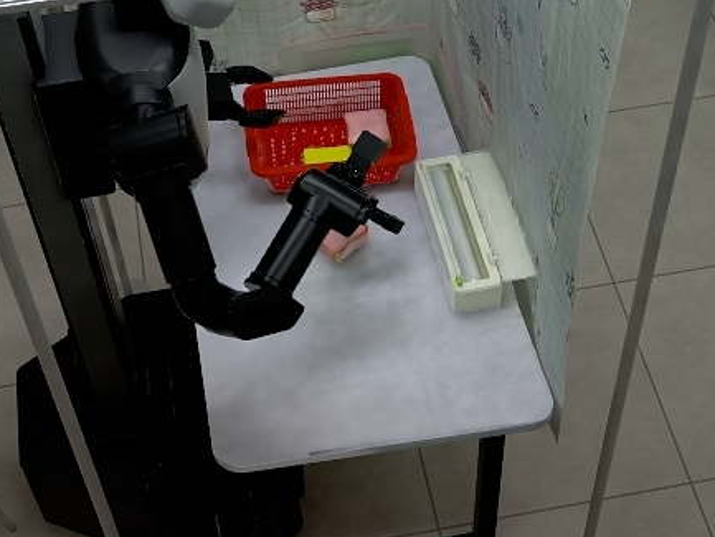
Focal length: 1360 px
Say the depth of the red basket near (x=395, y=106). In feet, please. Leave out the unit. 9.2
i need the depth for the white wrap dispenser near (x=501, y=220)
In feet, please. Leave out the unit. 8.6
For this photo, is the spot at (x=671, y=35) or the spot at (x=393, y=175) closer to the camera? spot at (x=393, y=175)
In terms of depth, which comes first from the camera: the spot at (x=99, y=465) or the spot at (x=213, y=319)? spot at (x=213, y=319)
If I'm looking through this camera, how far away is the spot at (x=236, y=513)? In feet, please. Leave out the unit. 9.8
